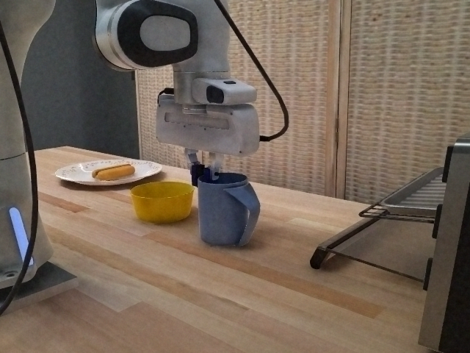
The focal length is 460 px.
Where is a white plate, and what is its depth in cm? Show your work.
Location: (85, 178)
Opposite edges: (55, 172), (158, 172)
Size in pixels = 158 - 55 = 103 px
Physical size ≈ 25.4 cm
Depth = focal length · physical size / size in pixels = 460 · 25.4 / 103 = 113.4 cm
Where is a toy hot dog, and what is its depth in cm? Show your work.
Location: (121, 169)
Opposite edges: (92, 176), (134, 168)
Size in pixels = √((134 - 92)² + (176 - 168)²) = 43 px
Physical size ≈ 10.4 cm
Depth = focal length · physical size / size in pixels = 460 · 10.4 / 43 = 111.3 cm
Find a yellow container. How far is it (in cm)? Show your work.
Location: (156, 203)
Opposite edges: (132, 202), (192, 202)
Size in pixels = 192 - 132 = 60 px
Physical size ≈ 10.8 cm
Depth = focal length · physical size / size in pixels = 460 · 10.8 / 60 = 82.8 cm
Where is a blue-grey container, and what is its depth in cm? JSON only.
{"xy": [228, 221], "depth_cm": 70.1}
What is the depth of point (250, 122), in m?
0.665
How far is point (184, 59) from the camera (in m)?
0.647
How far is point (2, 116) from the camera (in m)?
0.536
